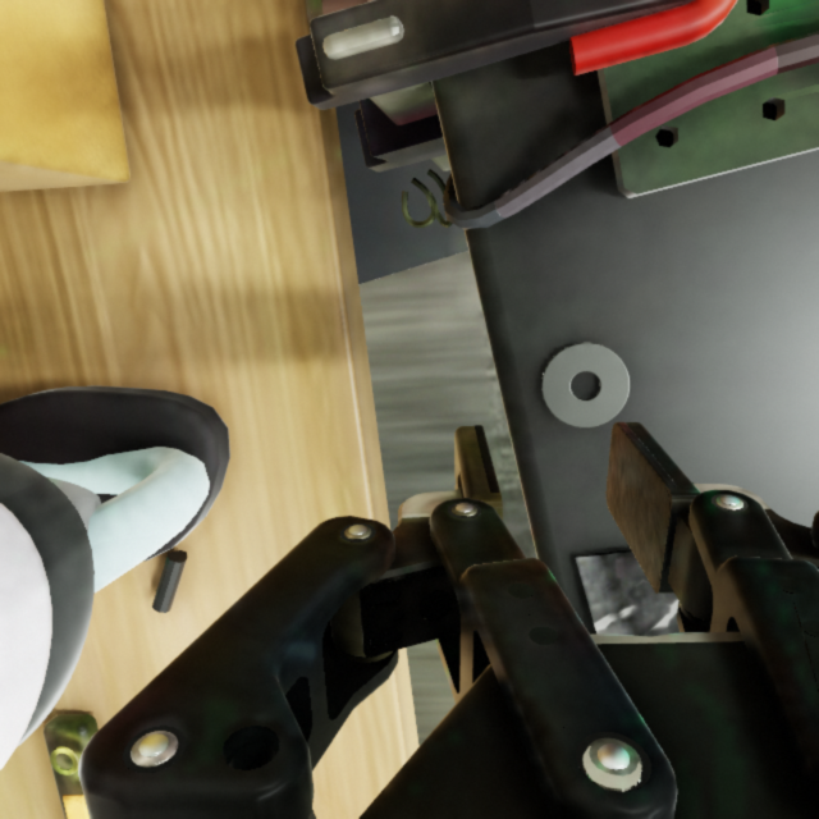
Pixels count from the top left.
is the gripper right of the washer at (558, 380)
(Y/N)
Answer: N
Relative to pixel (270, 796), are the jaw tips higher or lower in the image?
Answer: higher
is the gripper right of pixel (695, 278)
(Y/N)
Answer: N
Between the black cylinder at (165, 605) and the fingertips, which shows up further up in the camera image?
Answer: the fingertips
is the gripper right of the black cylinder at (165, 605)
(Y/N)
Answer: Y
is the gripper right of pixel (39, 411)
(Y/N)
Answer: Y
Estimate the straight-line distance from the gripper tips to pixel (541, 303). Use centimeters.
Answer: 5.8
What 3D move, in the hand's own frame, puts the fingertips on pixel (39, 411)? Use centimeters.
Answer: left: 19.4, down: 4.4, forward: 14.3
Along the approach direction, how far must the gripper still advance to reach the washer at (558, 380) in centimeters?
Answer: 4.5
